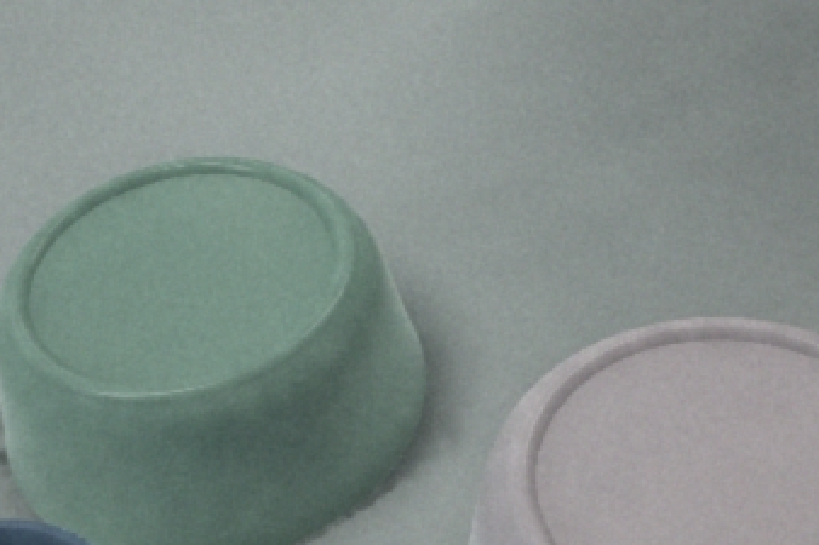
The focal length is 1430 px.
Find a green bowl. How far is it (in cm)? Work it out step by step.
Position in the image: (197, 342)
Edge pixels: (4, 440), (394, 284)
Apparent size = √((394 − 4)² + (440 − 284)²) = 420 px
True size ≈ 10.5 cm
Distance from the camera = focal length × true size / apparent size = 1430 × 10.5 / 420 = 35.8 cm
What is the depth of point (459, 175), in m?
0.443
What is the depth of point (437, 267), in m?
0.415
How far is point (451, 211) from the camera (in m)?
0.431
